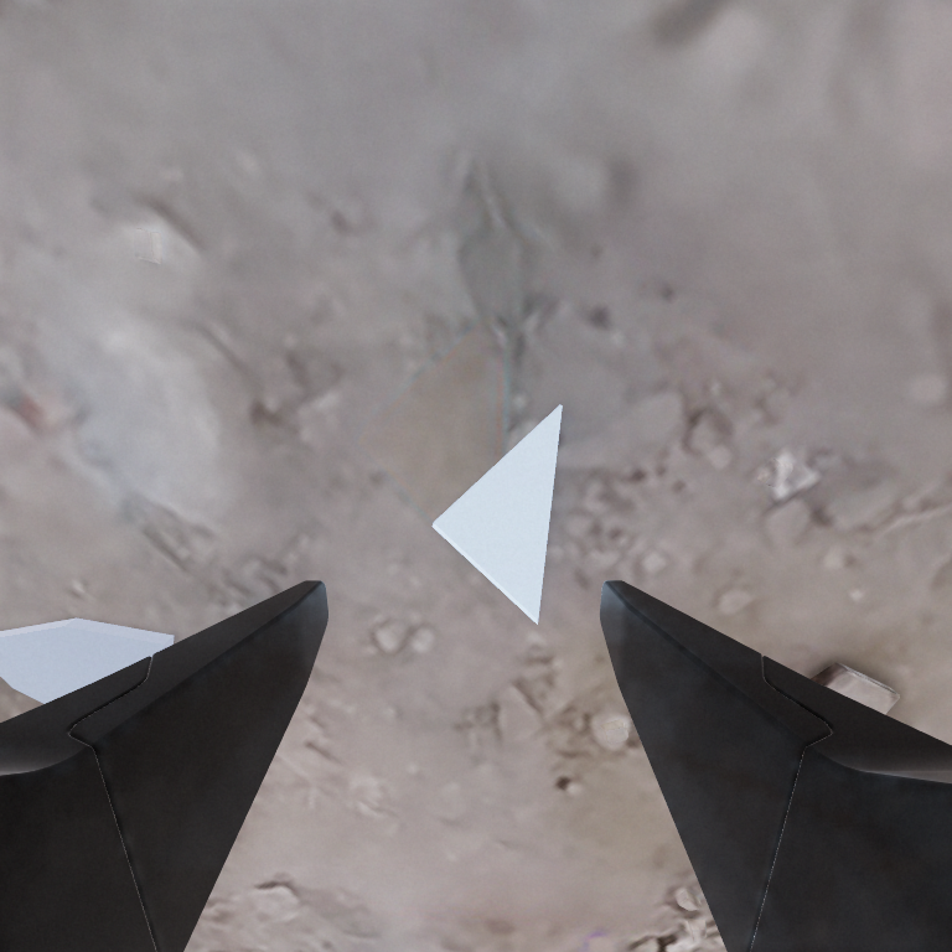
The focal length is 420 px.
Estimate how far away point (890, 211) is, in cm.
11.5
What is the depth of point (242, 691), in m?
0.064
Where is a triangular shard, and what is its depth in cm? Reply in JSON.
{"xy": [476, 527], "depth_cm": 13.6}
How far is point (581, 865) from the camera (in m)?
0.182
